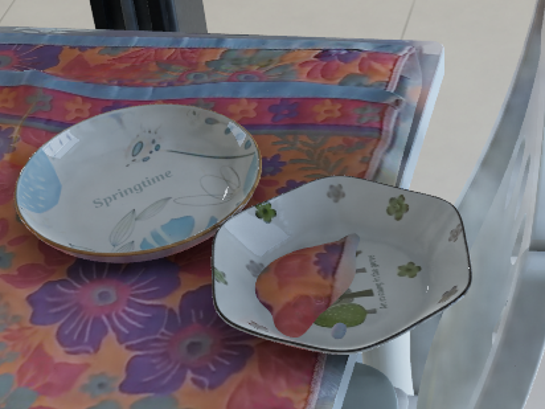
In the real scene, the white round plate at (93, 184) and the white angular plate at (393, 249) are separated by 27 centimeters, point to point.
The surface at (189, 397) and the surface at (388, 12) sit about 192 centimeters from each other.
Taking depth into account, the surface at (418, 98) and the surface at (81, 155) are 30 centimeters apart.
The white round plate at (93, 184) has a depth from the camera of 136 centimeters.
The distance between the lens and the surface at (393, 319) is 118 centimeters.
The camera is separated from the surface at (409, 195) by 125 centimeters.
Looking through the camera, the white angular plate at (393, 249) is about 125 centimeters away.
